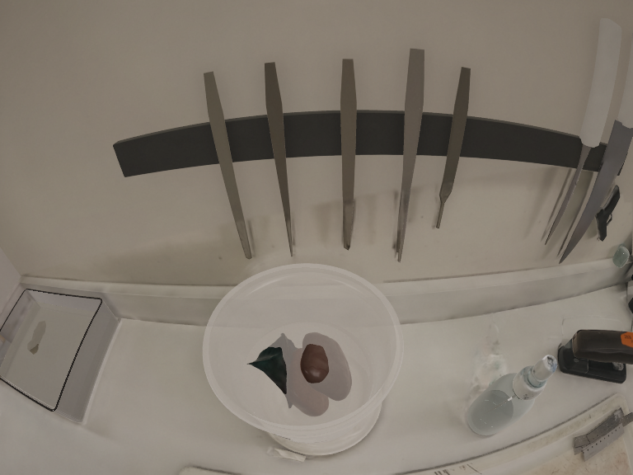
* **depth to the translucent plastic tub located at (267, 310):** 22.6 centimetres
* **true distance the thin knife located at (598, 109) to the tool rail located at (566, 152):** 5.2 centimetres
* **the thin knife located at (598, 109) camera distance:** 13.0 centimetres
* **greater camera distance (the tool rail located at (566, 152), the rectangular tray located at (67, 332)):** the rectangular tray
